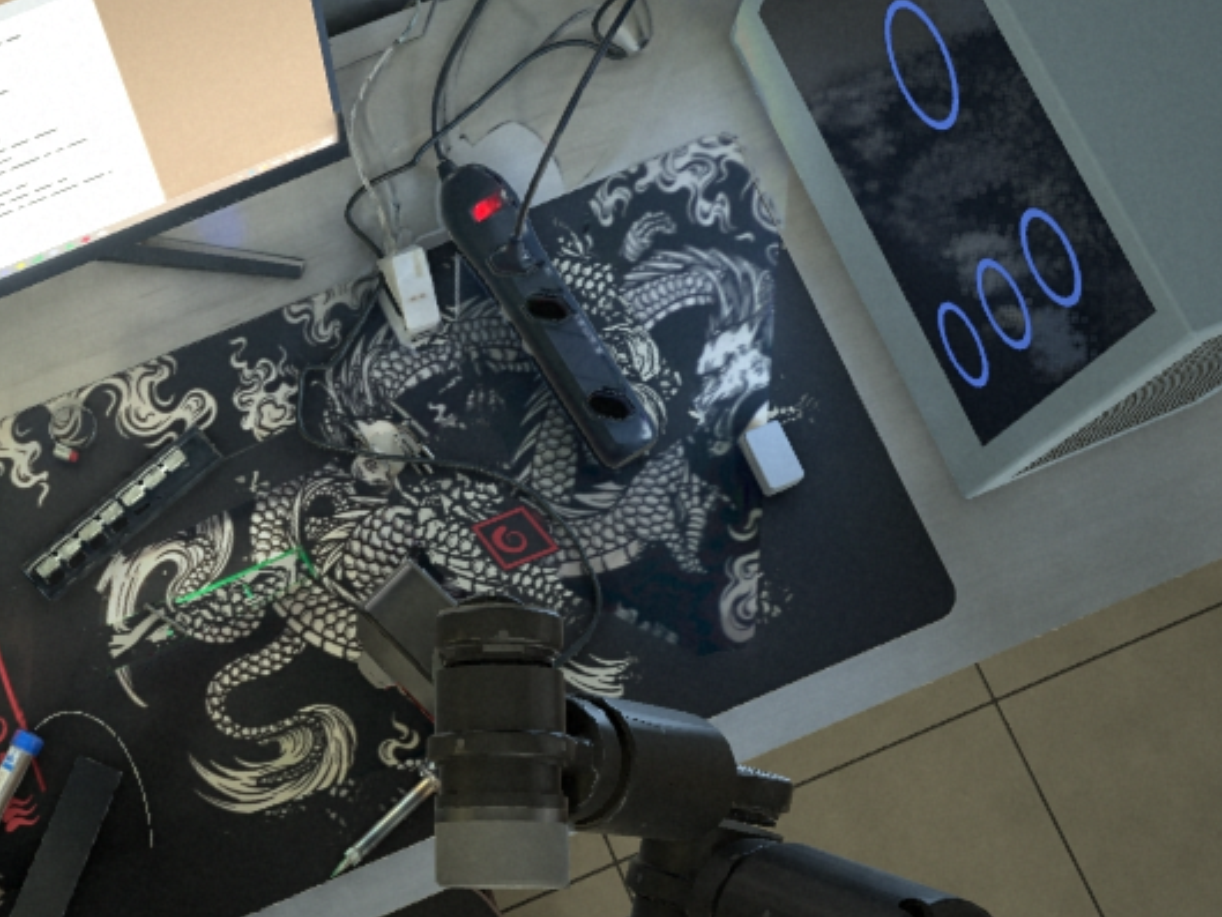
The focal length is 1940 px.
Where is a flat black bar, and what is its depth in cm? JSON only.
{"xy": [68, 844], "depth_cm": 133.9}
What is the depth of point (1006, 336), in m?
1.212
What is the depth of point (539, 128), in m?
1.497
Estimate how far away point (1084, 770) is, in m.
2.083
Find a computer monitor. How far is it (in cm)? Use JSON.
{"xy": [114, 81], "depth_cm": 122.5}
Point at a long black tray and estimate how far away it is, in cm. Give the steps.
Pixel: (121, 502)
Edge pixels: (34, 587), (209, 440)
Size in pixels = sqrt((209 - 34)**2 + (587 - 440)**2) = 229 px
Physical size ~ 16.4 cm
Distance = focal length * physical size / size in pixels = 1940 * 16.4 / 229 = 138.9 cm
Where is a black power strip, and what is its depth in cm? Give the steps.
Pixel: (530, 285)
Edge pixels: (450, 159), (630, 460)
Size in pixels = sqrt((630 - 450)**2 + (460 - 159)**2) = 351 px
Physical size ~ 26.5 cm
Distance = focal length * physical size / size in pixels = 1940 * 26.5 / 351 = 146.5 cm
